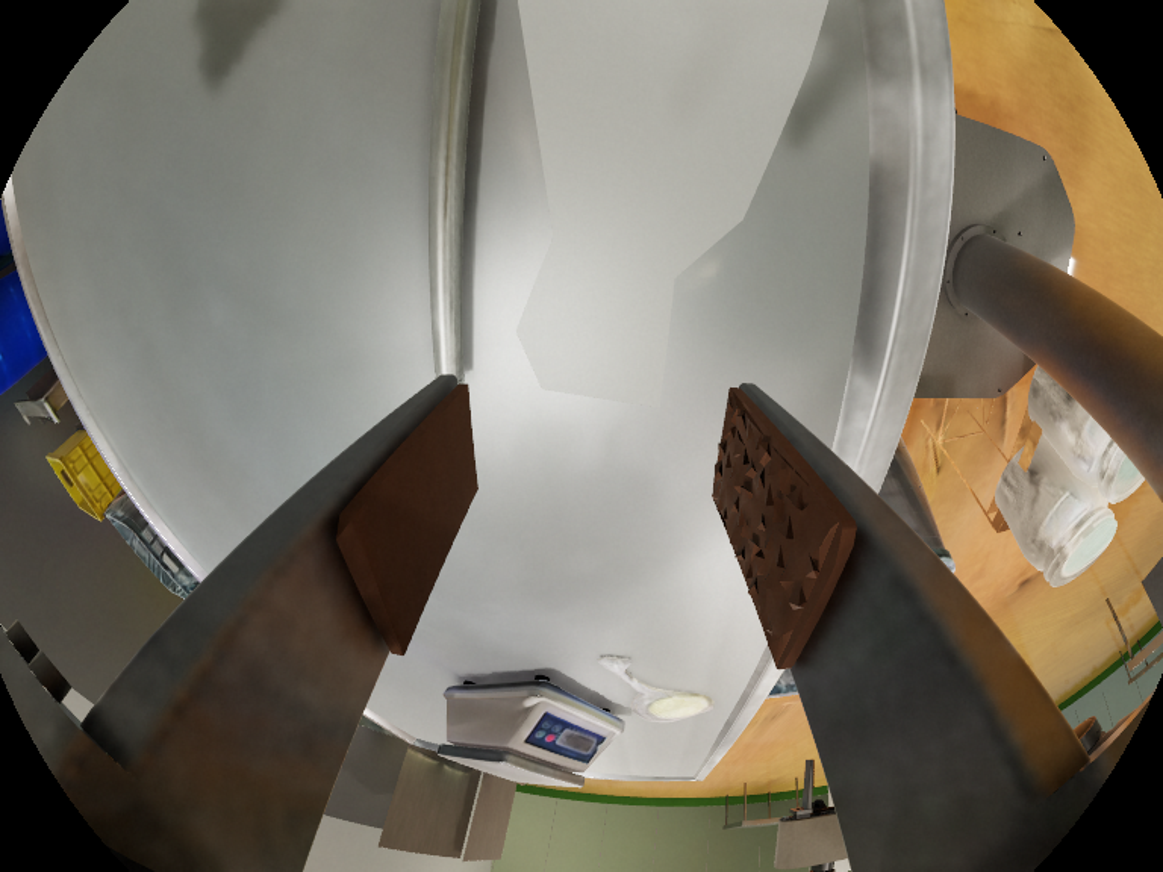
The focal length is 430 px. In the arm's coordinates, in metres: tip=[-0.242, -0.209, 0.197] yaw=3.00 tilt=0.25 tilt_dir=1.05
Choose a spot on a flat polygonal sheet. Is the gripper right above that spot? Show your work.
Flat polygonal sheet: pixel (653, 183)
Spot straight below the gripper: (628, 253)
Gap right in the picture ≈ 0.012 m
Gap up in the picture ≈ 0.039 m
Picture right, in the arm's axes = (cos(yaw), sin(yaw)) = (cos(3.00), sin(3.00)) = (-0.990, 0.141)
Picture up, in the arm's axes = (-sin(yaw), cos(yaw)) = (-0.141, -0.990)
Move = gap right * picture right + gap up * picture up = 0.012 * (-0.990, 0.141) + 0.039 * (-0.141, -0.990) = (-0.017, -0.037) m
New position = tip + move = (-0.242, -0.209) + (-0.017, -0.037) = (-0.259, -0.246) m
Length of the move = sqrt((-0.017)^2 + (-0.037)^2) = 0.041 m
Lined up (within 0.02 m)? 0.041 >= 0.02, so no
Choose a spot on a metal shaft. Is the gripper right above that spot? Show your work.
Metal shaft: pixel (452, 14)
Spot straight below the gripper: (628, 253)
Gap right in the picture ≈ -0.085 m
Gap up in the picture ≈ 0.133 m
Picture right, in the arm's axes = (cos(yaw), sin(yaw)) = (cos(3.00), sin(3.00)) = (-0.990, 0.141)
Picture up, in the arm's axes = (-sin(yaw), cos(yaw)) = (-0.141, -0.990)
Move = gap right * picture right + gap up * picture up = -0.085 * (-0.990, 0.141) + 0.133 * (-0.141, -0.990) = (0.065, -0.144) m
New position = tip + move = (-0.242, -0.209) + (0.065, -0.144) = (-0.177, -0.353) m
Length of the move = sqrt(0.065^2 + (-0.144)^2) = 0.158 m
Lined up (within 0.02 m)? 0.158 >= 0.02, so no
